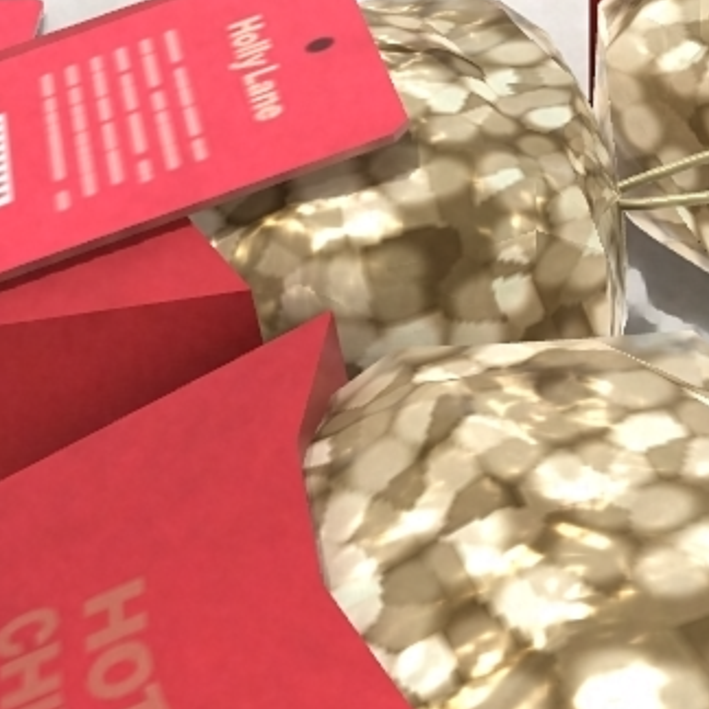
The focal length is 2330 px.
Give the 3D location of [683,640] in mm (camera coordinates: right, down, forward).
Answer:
(24, 21, 167)

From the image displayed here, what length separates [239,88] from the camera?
0.245 meters

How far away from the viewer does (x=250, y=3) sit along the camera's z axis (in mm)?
262

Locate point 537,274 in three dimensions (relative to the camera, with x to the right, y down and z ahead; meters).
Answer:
(0.018, -0.008, 0.228)

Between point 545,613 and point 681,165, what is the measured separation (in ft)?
0.311

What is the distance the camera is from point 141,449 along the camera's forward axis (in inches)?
7.99

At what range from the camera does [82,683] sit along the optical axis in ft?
0.588

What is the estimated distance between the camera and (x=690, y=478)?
0.183 m

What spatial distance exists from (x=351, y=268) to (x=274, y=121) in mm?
21

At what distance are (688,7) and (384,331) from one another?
65mm

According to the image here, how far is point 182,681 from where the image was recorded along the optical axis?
176 millimetres

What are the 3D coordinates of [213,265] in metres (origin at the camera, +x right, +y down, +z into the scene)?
(-0.013, -0.008, 0.221)

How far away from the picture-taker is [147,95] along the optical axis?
250 mm

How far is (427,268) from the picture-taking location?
223mm

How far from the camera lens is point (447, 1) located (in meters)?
0.262

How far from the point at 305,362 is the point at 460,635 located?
40 millimetres
